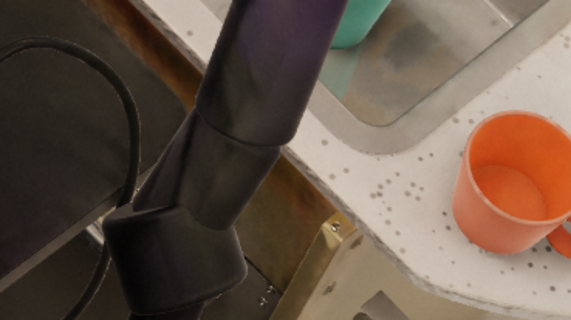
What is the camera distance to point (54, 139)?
1.07 metres

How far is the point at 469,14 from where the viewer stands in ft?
4.61

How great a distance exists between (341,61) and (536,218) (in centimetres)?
15.4

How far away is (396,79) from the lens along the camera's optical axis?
4.514 ft

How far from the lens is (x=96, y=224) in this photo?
1.37 meters

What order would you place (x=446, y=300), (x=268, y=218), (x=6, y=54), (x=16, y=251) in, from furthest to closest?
1. (x=446, y=300)
2. (x=268, y=218)
3. (x=16, y=251)
4. (x=6, y=54)

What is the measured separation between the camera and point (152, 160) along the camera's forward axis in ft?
3.53

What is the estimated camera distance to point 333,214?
1.27 m

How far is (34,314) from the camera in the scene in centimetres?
155.0

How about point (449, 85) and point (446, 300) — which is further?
point (446, 300)

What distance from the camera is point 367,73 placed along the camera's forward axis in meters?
1.37

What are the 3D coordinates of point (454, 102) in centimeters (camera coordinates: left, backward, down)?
(-7.8, -129.6, -2.7)

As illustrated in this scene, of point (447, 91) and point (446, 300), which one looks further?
point (446, 300)

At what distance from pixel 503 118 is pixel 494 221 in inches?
1.98

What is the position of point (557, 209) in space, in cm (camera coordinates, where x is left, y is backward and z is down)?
(-12.3, -126.2, 2.2)

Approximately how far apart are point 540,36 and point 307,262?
15.9 centimetres

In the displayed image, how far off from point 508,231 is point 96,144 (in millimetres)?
237

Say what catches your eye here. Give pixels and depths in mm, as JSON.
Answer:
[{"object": "orange cup", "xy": [519, 204], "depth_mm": 1271}]
